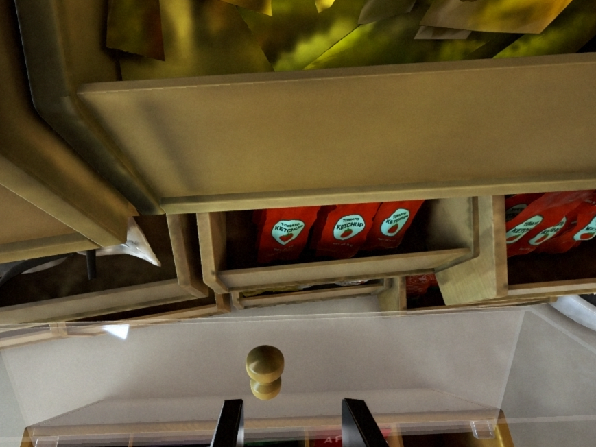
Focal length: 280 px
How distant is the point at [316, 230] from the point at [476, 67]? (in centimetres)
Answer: Approximately 15 centimeters
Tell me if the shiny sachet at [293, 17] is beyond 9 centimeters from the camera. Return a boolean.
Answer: False
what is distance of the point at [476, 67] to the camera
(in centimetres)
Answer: Approximately 6 centimeters
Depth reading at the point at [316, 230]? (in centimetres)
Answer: Approximately 20 centimeters
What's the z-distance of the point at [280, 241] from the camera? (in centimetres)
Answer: Approximately 19 centimeters
